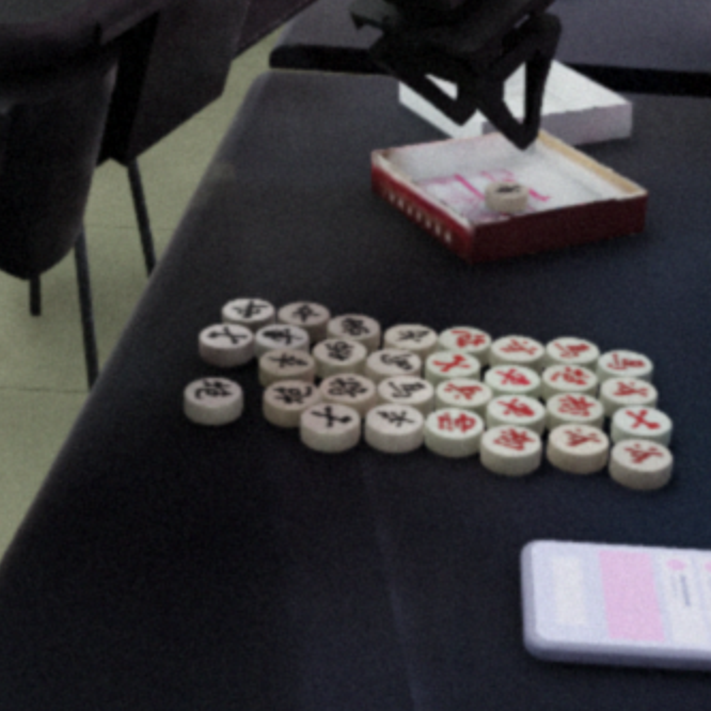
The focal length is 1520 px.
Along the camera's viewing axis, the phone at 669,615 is 22.0 inches out.
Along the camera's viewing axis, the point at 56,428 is 83.4 inches out.
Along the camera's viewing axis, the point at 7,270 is 21.6 inches out.
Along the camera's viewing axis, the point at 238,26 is 24.6 inches out.
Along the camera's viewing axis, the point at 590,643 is 21.4 inches out.
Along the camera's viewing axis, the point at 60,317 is 95.3 inches out.
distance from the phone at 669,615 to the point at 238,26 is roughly 11.5 inches
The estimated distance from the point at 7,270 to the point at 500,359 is 10.6 inches.
